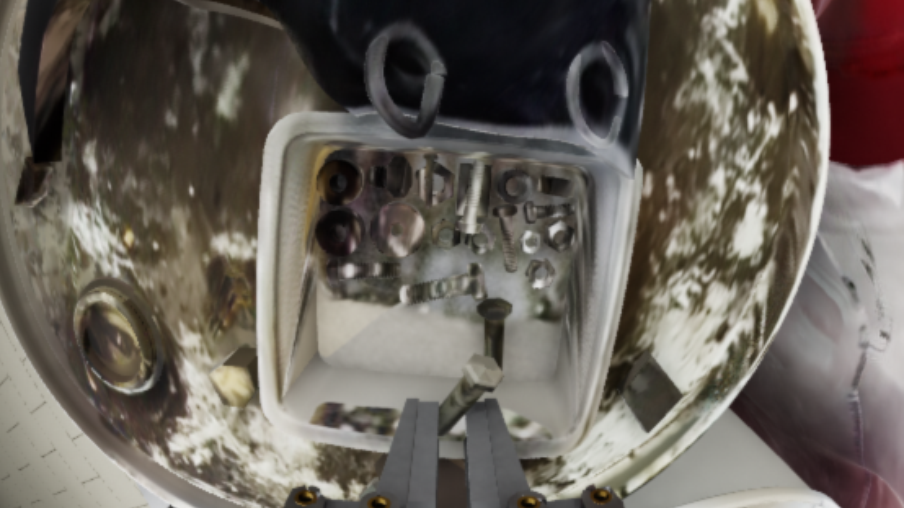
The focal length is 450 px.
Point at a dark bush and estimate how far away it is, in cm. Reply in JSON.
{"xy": [354, 227], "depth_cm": 19.5}
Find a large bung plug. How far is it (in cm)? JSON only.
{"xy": [108, 329], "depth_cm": 22.3}
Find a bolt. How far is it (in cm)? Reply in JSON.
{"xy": [475, 383], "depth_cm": 13.6}
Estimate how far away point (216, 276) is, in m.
0.221
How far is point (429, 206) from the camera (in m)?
0.190
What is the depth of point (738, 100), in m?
0.208
